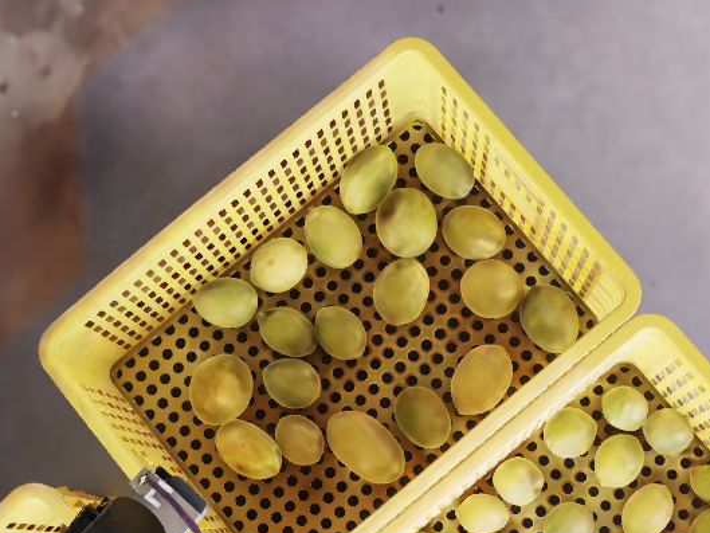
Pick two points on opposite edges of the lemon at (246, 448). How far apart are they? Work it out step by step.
Physical size ~ 7.8 cm
Edges: (220, 427), (276, 473)
Size in pixels = sqrt((276 - 220)**2 + (473 - 427)**2) = 72 px
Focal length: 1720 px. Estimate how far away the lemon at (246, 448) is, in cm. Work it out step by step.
Distance from the camera = focal length * physical size / size in pixels = 1720 * 7.8 / 72 = 186.3 cm
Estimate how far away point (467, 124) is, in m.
1.727
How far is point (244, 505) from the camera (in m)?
1.862
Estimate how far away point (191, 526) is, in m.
1.360
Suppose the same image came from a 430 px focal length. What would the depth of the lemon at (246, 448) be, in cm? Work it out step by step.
Distance from the camera = focal length * physical size / size in pixels = 430 * 7.8 / 72 = 46.6 cm
